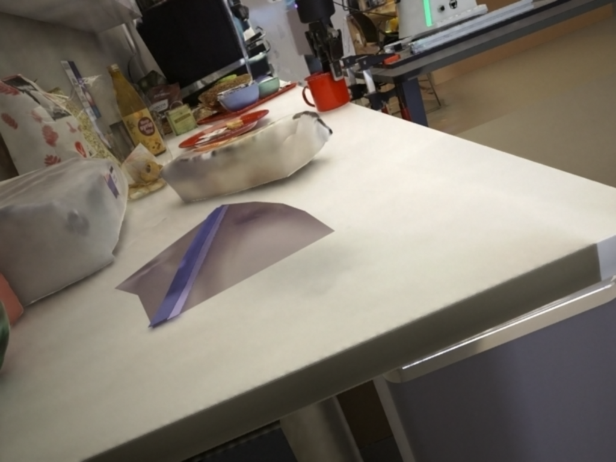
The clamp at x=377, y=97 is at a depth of 119.6 cm.
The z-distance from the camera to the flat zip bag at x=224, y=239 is 53.2 cm.
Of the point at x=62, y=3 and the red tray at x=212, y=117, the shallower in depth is the point at x=62, y=3.
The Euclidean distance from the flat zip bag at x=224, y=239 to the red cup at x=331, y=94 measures 61.2 cm.
